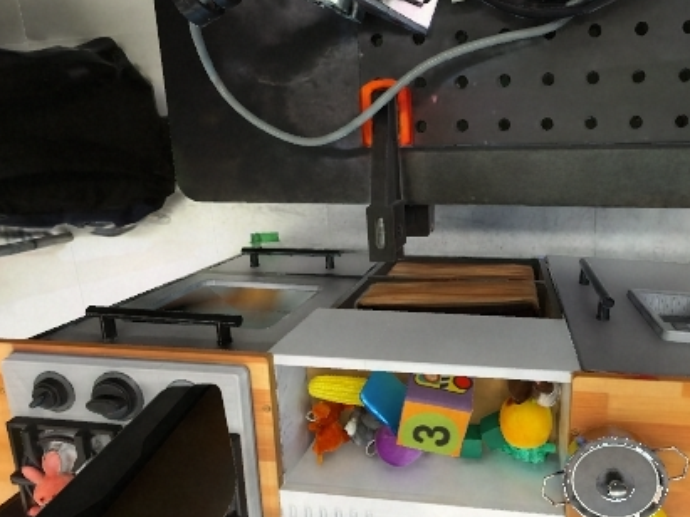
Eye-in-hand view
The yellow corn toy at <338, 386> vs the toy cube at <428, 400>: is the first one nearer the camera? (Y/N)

N

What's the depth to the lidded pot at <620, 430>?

about 39.5 cm

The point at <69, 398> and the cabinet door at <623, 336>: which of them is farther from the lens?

the point at <69, 398>

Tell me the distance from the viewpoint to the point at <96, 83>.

about 101.8 cm

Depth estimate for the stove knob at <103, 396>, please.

about 57.5 cm

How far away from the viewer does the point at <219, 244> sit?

about 121.5 cm

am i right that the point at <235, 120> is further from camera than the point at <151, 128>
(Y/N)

N

